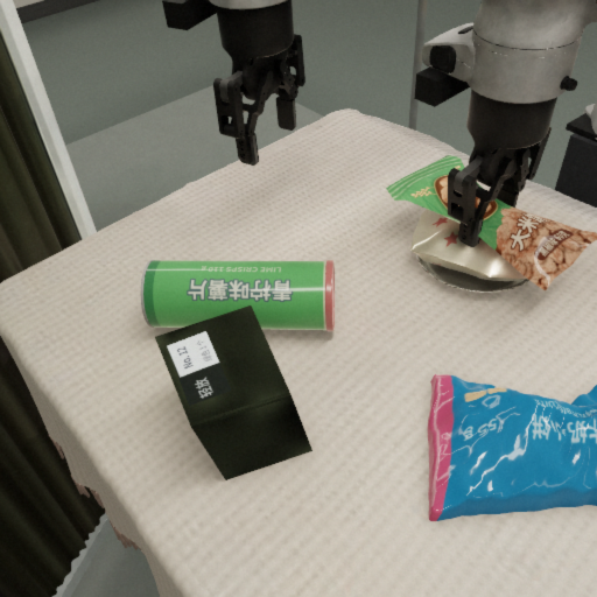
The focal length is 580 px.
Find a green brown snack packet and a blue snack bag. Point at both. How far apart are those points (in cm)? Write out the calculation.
Green brown snack packet: pixel (554, 244), depth ≈ 58.4 cm
Blue snack bag: pixel (487, 473), depth ≈ 45.9 cm
Offset across the image ≈ 22.0 cm
Depth offset = 58.4 - 45.9 = 12.5 cm
Distance = √(offset across the image² + depth offset²) = √(22.0² + 12.5²) = 25.3 cm
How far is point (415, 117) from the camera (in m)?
1.471
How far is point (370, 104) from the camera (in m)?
2.399
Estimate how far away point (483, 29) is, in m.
0.480
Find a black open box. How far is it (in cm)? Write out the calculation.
Pixel: (217, 370)
Edge pixels: (204, 320), (263, 467)
Size in pixels = √((263 - 204)² + (467 - 320)²) = 158 px
Real size ≈ 13.5 cm
Depth = focal length × real size / size in pixels = 580 × 13.5 / 158 = 49.6 cm
